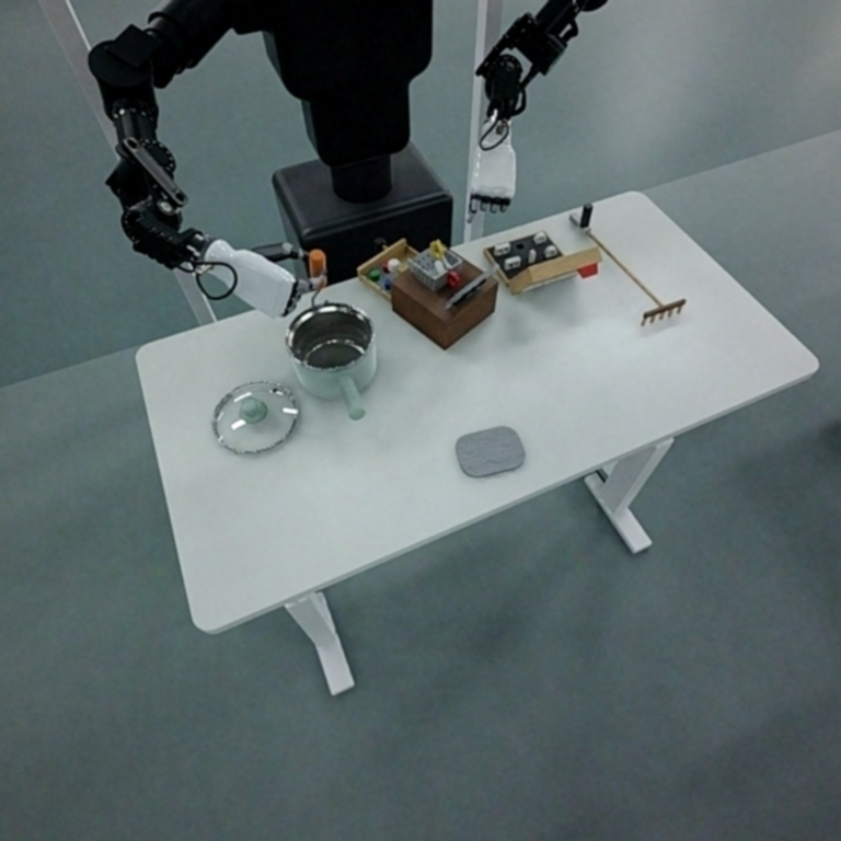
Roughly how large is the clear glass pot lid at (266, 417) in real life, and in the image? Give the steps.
Real span ≈ 15.4 cm
Opposite edges: (212, 417), (297, 417)
Span in the image = 297 − 212 = 85 px
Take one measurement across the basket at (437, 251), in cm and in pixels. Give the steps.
Real span ≈ 8.2 cm
Opposite edges: (423, 283), (450, 251)
Span in the image = √((450 − 423)² + (283 − 251)²) = 42 px
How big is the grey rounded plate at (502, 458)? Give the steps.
Real span ≈ 11.7 cm
Opposite edges: (457, 459), (522, 443)
Span in the image = √((522 − 457)² + (459 − 443)²) = 67 px
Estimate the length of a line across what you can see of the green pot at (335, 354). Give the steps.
Real span ≈ 14.9 cm
Opposite edges: (292, 361), (375, 361)
Span in the image = 375 − 292 = 83 px
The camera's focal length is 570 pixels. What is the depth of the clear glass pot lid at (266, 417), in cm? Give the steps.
Depth = focal length × real span / span in the image = 570 × 15.4 / 85 = 103.3 cm
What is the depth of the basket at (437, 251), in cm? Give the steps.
Depth = focal length × real span / span in the image = 570 × 8.2 / 42 = 111.3 cm
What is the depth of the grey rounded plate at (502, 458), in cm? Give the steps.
Depth = focal length × real span / span in the image = 570 × 11.7 / 67 = 99.5 cm
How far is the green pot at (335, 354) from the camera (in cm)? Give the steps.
Depth = focal length × real span / span in the image = 570 × 14.9 / 83 = 102.3 cm
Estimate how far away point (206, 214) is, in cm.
268.3
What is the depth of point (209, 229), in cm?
262.3
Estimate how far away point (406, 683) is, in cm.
157.4
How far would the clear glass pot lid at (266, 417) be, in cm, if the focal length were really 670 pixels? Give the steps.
Depth = focal length × real span / span in the image = 670 × 15.4 / 85 = 121.4 cm
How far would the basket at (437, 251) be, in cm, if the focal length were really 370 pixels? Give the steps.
Depth = focal length × real span / span in the image = 370 × 8.2 / 42 = 72.2 cm
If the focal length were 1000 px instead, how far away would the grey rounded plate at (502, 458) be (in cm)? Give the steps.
Depth = focal length × real span / span in the image = 1000 × 11.7 / 67 = 174.6 cm
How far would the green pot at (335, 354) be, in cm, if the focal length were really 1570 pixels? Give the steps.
Depth = focal length × real span / span in the image = 1570 × 14.9 / 83 = 281.8 cm
